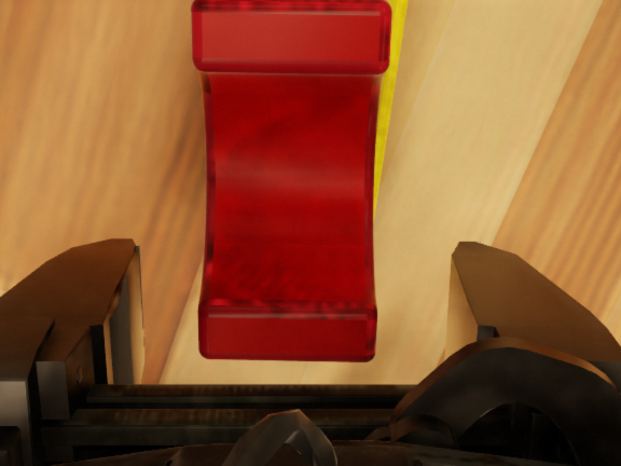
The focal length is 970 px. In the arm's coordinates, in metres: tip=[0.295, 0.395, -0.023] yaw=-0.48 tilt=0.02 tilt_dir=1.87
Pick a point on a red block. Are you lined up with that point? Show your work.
Red block: pixel (289, 187)
Where the gripper would land: (294, 248)
Offset right in the picture ≈ 0.000 m
Offset up in the picture ≈ 0.016 m
Picture right, in the arm's axes = (cos(yaw), sin(yaw)) = (cos(-0.48), sin(-0.48)) = (0.887, -0.462)
Picture up, in the arm's axes = (-sin(yaw), cos(yaw)) = (0.462, 0.887)
Move = offset right × picture right + offset up × picture up = 0.000 × (0.887, -0.462) + 0.016 × (0.462, 0.887) = (0.007, 0.014) m
Target = tip + move = (0.295, 0.395) + (0.007, 0.014) = (0.302, 0.409) m
Distance to move = √(0.007² + 0.014²) = 0.016 m
Lined up (within 0.02 m)? 0.016 < 0.02, so yes
